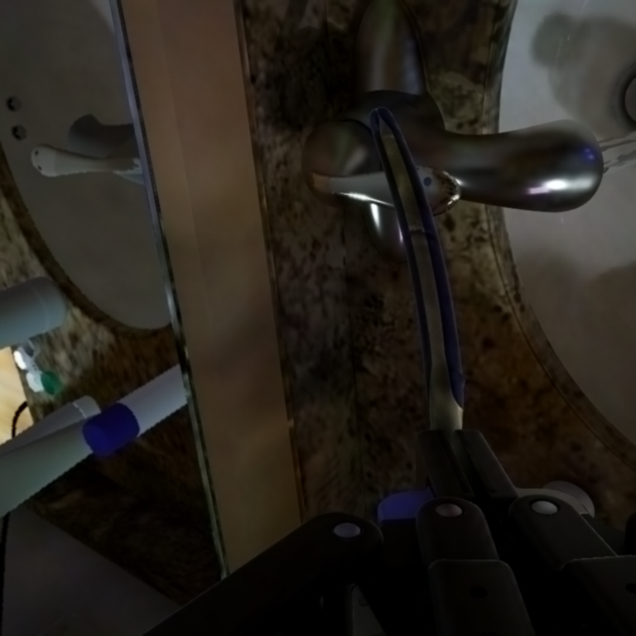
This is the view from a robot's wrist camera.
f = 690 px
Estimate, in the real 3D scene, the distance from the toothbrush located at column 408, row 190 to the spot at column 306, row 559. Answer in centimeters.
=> ~13.2 centimeters
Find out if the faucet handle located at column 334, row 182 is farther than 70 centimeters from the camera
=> no
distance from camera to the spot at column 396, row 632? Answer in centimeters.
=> Around 11.6 centimeters.
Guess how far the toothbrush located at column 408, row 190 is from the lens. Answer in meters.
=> The camera is 0.211 meters from the toothbrush located at column 408, row 190.
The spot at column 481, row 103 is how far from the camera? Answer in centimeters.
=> The depth is 38.8 centimeters.
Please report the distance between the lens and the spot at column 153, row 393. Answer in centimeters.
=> Roughly 39.2 centimeters from the viewpoint.
